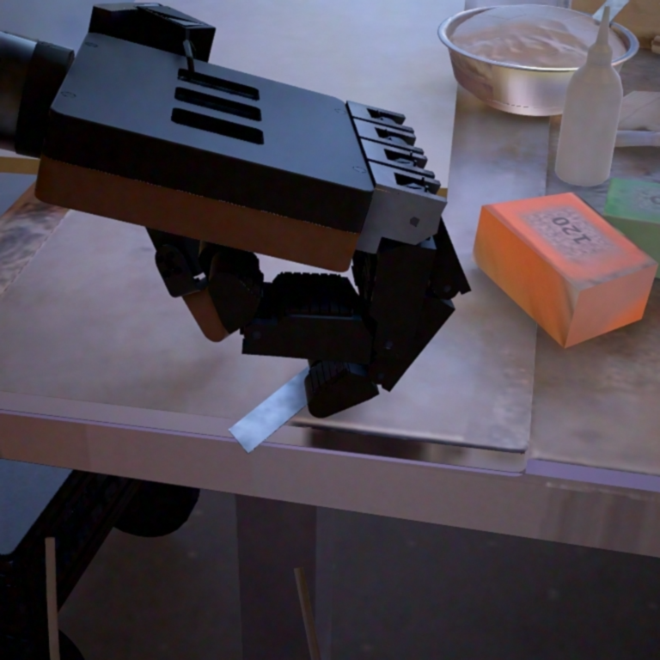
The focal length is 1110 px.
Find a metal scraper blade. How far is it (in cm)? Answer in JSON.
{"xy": [265, 419], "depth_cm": 52.2}
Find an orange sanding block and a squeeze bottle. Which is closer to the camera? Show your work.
Orange sanding block: pixel (583, 290), depth ≈ 56.2 cm
Squeeze bottle: pixel (602, 110), depth ≈ 71.6 cm
Depths: 56.2 < 71.6
Answer: orange sanding block
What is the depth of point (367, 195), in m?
0.400
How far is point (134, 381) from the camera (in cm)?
54.8
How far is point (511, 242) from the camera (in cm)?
60.7
